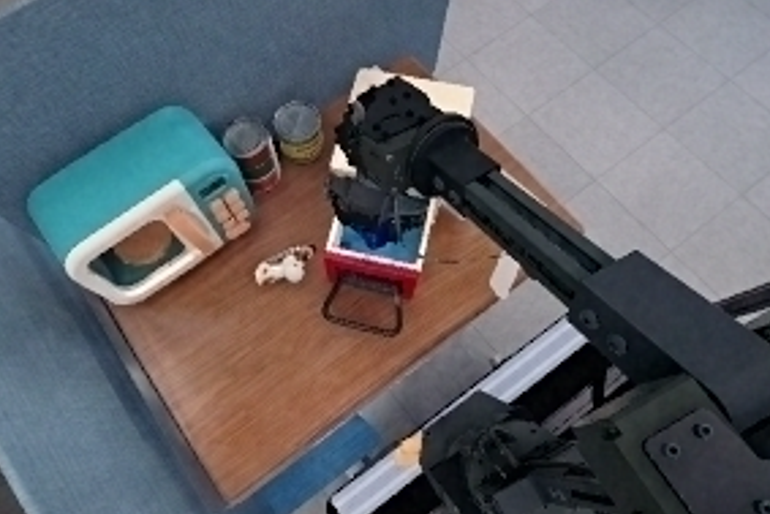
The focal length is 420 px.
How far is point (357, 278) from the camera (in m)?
0.519
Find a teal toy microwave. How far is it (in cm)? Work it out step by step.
Location: (186, 202)
Endpoints: (60, 263), (225, 153)
Size in pixels = √((225 − 60)² + (263 − 153)²) = 198 px
Real size ≈ 20.9 cm
Depth = focal length × real size / size in pixels = 420 × 20.9 / 198 = 44.3 cm
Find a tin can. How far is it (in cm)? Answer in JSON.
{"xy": [300, 131], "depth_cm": 57.5}
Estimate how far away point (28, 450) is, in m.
0.406
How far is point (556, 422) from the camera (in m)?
0.512
